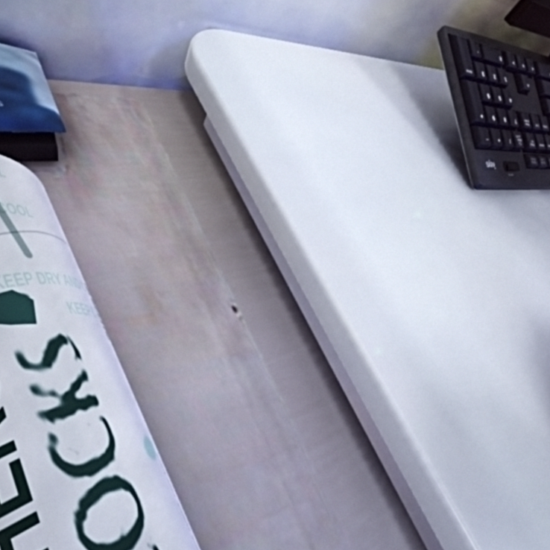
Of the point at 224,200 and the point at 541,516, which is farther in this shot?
the point at 224,200

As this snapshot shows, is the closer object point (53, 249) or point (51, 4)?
point (53, 249)

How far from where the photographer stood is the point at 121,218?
0.661 ft

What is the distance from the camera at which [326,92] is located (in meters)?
0.29

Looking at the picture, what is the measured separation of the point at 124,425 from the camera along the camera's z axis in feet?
0.32

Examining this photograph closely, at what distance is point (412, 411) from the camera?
0.16 metres

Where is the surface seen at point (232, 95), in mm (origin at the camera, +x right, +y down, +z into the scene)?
(-32, -116, 229)

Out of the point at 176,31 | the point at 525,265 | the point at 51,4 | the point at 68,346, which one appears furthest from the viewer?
the point at 525,265

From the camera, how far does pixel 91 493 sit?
0.08 metres

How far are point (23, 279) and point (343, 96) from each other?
28.5 cm

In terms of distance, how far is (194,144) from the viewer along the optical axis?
0.887 ft

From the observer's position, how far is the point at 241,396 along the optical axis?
0.599 feet

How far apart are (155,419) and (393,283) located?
14.8cm

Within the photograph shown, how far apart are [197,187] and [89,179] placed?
7.6cm

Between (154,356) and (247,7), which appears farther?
(247,7)

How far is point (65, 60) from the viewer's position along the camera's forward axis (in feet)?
0.74

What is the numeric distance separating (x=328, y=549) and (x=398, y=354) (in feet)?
0.34

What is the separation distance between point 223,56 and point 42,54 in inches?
4.88

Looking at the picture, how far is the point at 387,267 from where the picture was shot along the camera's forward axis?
0.695 feet

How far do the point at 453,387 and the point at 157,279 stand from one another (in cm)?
16.6

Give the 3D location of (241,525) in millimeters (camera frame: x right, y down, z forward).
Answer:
(-18, 118, 150)

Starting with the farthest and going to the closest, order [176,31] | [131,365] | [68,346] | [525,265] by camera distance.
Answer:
[525,265] > [176,31] > [131,365] > [68,346]

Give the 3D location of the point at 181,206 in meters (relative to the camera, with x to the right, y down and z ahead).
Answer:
(-0.069, -0.046, 0.231)
